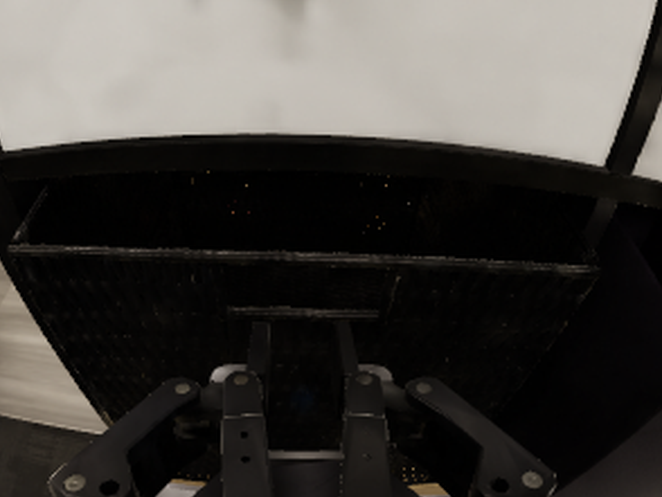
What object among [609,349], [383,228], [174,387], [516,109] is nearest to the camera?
[174,387]

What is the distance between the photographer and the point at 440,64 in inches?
7.06

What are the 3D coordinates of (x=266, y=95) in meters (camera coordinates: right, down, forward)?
(-0.027, -0.069, 0.188)

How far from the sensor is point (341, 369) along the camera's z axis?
5.79 inches

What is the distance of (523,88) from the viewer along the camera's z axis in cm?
18.5

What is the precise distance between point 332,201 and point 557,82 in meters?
0.403

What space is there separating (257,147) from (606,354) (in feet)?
0.756

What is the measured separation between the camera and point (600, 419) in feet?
0.733

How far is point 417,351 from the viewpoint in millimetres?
249

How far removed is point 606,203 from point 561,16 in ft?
0.365

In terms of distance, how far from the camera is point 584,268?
205 millimetres

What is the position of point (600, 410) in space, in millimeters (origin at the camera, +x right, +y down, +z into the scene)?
(168, 94, 225)

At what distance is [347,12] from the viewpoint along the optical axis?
0.165m

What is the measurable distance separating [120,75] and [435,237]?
0.389 meters

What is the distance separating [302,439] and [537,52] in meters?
0.310

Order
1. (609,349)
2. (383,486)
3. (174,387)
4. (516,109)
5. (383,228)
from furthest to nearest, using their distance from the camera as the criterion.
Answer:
(383,228) > (609,349) > (516,109) > (174,387) > (383,486)

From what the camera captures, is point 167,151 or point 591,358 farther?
point 591,358

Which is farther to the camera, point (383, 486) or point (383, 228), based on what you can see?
point (383, 228)

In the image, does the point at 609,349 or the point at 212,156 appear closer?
the point at 212,156

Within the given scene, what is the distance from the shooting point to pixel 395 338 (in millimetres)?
240

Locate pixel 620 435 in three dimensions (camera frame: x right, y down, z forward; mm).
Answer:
(169, 101, 201)

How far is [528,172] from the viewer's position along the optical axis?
0.689 ft

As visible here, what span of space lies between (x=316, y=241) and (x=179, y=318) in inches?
15.60
